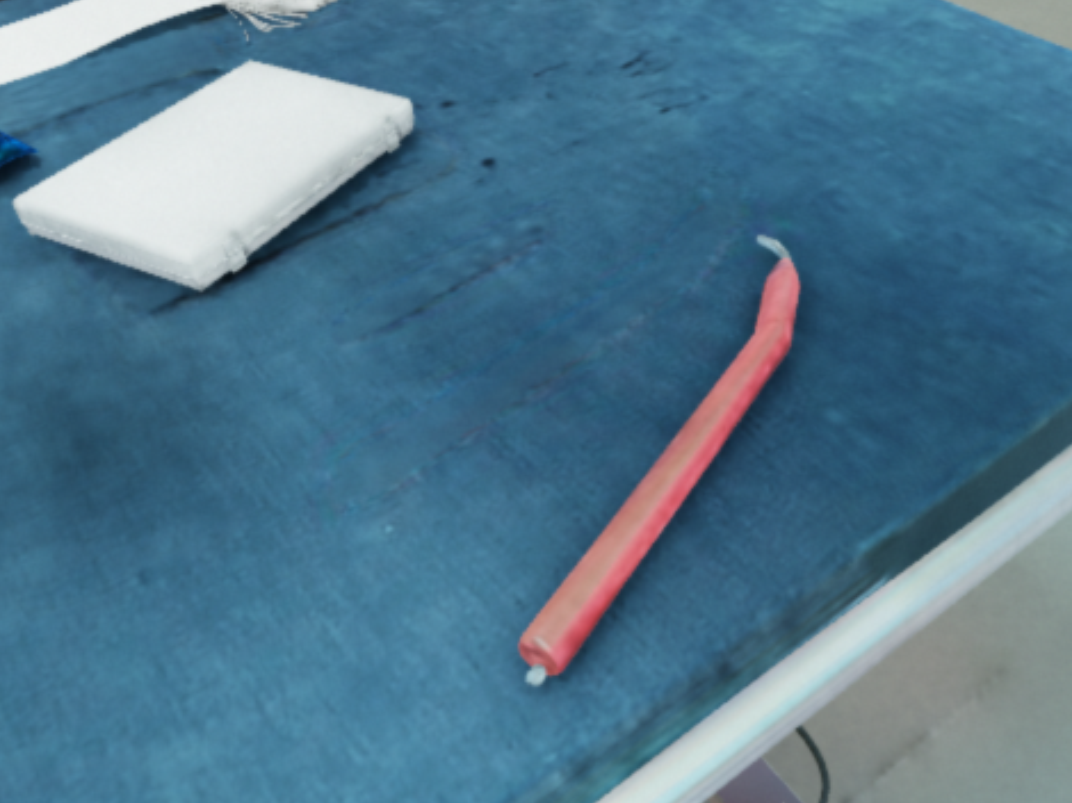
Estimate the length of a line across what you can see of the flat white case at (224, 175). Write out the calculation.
Actual size ≈ 14.2 cm
Edge pixels: (93, 252), (373, 89)
Size in pixels = √((373 - 93)² + (252 - 89)²) = 324 px
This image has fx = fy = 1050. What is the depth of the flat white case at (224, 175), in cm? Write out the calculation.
Distance = focal length × actual size / size in pixels = 1050 × 14.2 / 324 = 46.0 cm
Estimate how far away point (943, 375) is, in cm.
36.0
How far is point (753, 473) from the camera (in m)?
0.327
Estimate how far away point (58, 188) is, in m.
0.421
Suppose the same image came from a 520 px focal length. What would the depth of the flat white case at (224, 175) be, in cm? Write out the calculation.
Distance = focal length × actual size / size in pixels = 520 × 14.2 / 324 = 22.8 cm
